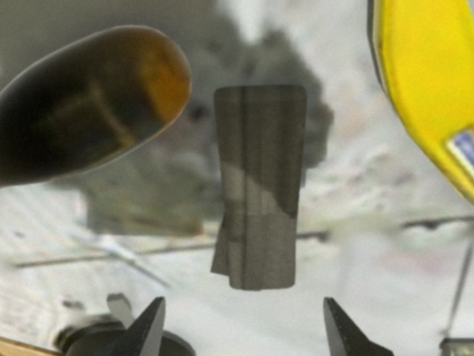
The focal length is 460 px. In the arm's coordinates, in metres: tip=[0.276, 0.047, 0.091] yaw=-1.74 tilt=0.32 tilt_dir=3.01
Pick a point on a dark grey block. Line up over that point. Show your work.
Dark grey block: pixel (270, 178)
Going straight down, the gripper lands at: (243, 221)
Offset right in the picture ≈ 0.009 m
Offset up in the picture ≈ 0.022 m
Picture right, in the arm's axes = (cos(yaw), sin(yaw)) = (cos(-1.74), sin(-1.74)) = (-0.168, -0.986)
Picture up, in the arm's axes = (-sin(yaw), cos(yaw)) = (0.986, -0.168)
Move = offset right · picture right + offset up · picture up = 0.009 · (-0.168, -0.986) + 0.022 · (0.986, -0.168) = (0.020, -0.013) m
Goal = tip + move = (0.276, 0.047) + (0.020, -0.013) = (0.296, 0.034) m
Distance to move = √(0.020² + (-0.013)²) = 0.024 m
Lined up to begin with (within 0.02 m)? 0.024 ≥ 0.02, so no
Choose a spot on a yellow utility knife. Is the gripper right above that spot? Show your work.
Yellow utility knife: pixel (427, 94)
Going straight down, the gripper lands at: (243, 221)
Offset right in the picture ≈ 0.057 m
Offset up in the picture ≈ 0.057 m
Picture right, in the arm's axes = (cos(yaw), sin(yaw)) = (cos(-1.74), sin(-1.74)) = (-0.168, -0.986)
Picture up, in the arm's axes = (-sin(yaw), cos(yaw)) = (0.986, -0.168)
Move = offset right · picture right + offset up · picture up = 0.057 · (-0.168, -0.986) + 0.057 · (0.986, -0.168) = (0.047, -0.066) m
Goal = tip + move = (0.276, 0.047) + (0.047, -0.066) = (0.323, -0.019) m
Distance to move = √(0.047² + (-0.066)²) = 0.081 m
Lined up (within 0.02 m)? 0.081 ≥ 0.02, so no
